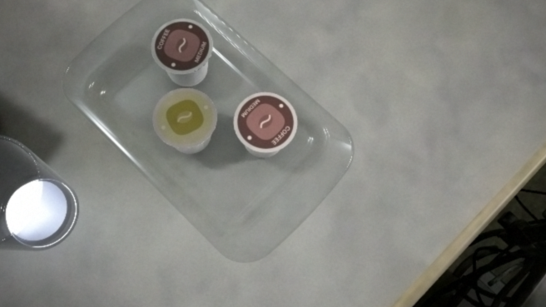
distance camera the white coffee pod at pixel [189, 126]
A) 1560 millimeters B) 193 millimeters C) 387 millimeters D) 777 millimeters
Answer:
C
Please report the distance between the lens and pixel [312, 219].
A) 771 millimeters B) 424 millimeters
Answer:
B
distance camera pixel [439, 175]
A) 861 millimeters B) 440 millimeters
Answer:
B
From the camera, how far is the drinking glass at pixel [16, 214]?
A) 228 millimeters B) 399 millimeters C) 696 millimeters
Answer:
B
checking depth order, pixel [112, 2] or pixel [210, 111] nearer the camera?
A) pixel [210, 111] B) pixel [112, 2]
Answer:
A
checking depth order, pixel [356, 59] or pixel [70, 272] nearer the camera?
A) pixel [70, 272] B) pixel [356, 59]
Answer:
A
